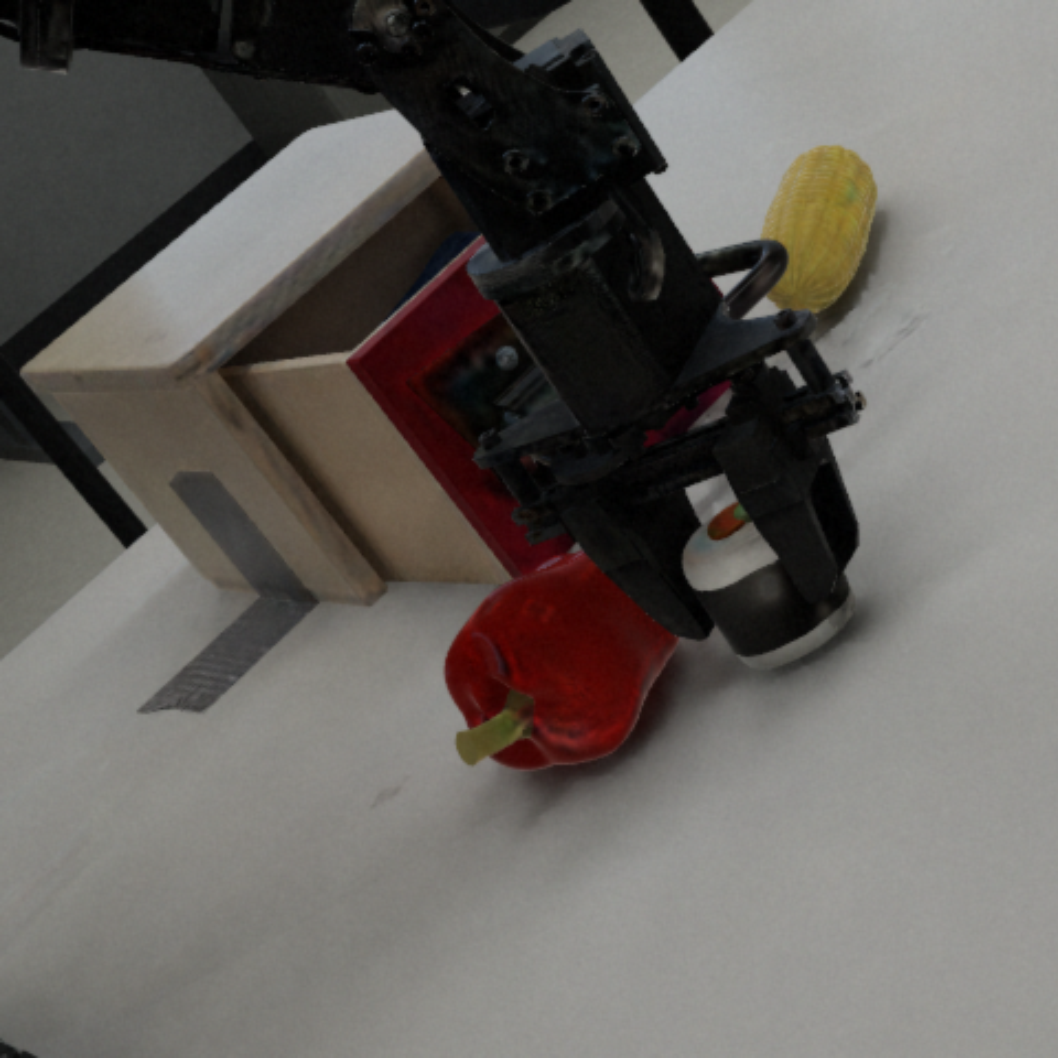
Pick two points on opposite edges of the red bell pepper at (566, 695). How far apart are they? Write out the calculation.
Real size ≈ 5.1 cm
Edge pixels: (474, 611), (620, 744)
Size in the image = √((620 − 474)² + (744 − 611)²) = 197 px
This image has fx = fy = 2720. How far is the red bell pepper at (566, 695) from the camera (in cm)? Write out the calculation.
Depth = focal length × real size / size in the image = 2720 × 5.1 / 197 = 70.4 cm
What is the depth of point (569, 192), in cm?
62.5
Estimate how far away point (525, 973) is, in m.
0.637
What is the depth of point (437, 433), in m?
0.809
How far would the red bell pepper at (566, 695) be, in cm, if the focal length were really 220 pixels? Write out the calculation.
Depth = focal length × real size / size in the image = 220 × 5.1 / 197 = 5.7 cm
